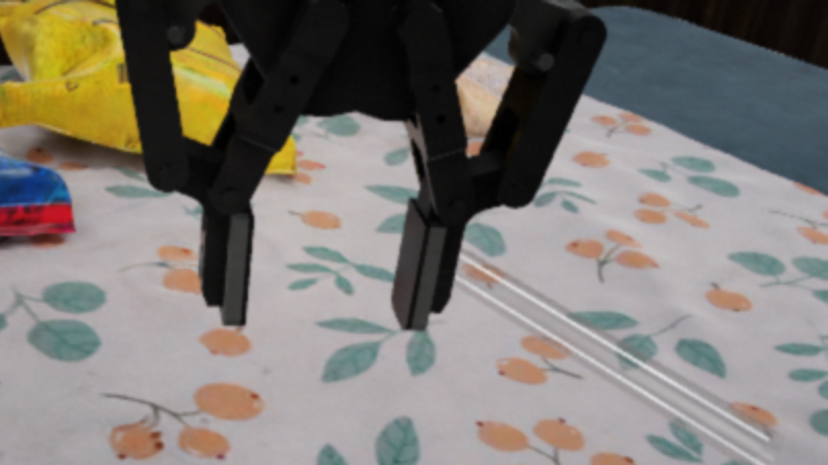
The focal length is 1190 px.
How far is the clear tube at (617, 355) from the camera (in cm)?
55.3
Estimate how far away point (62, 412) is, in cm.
47.9
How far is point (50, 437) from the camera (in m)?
0.46
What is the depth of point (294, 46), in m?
0.31
